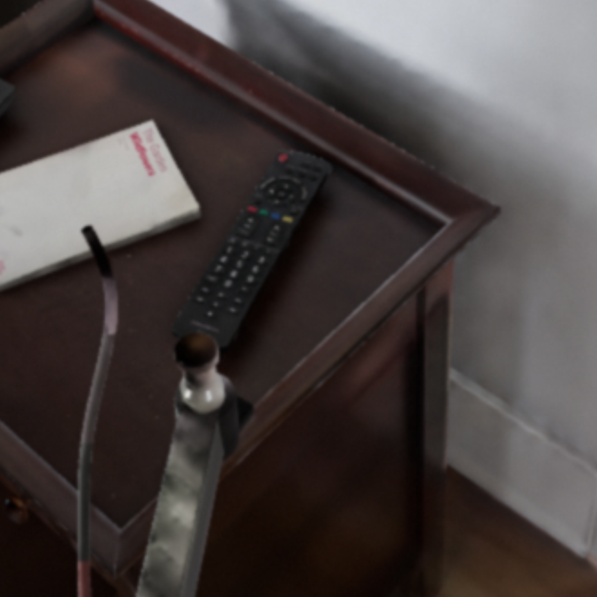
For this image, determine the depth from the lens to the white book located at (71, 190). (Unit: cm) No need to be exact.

Looking through the camera, the white book located at (71, 190) is about 118 cm away.

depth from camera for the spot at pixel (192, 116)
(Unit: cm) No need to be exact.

From where the picture was taken, the spot at pixel (192, 116) is about 123 cm away.

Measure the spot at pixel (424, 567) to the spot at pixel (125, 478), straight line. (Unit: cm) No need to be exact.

The spot at pixel (424, 567) and the spot at pixel (125, 478) sit about 62 cm from each other.

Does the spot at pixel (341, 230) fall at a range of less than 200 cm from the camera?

Yes.

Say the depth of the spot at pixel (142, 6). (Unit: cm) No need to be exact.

The spot at pixel (142, 6) lies at roughly 129 cm from the camera.

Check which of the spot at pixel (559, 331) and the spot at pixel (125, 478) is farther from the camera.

Of the spot at pixel (559, 331) and the spot at pixel (125, 478), the one farther from the camera is the spot at pixel (559, 331).

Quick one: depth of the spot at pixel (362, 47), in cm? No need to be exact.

The camera's distance to the spot at pixel (362, 47) comes out to 130 cm.

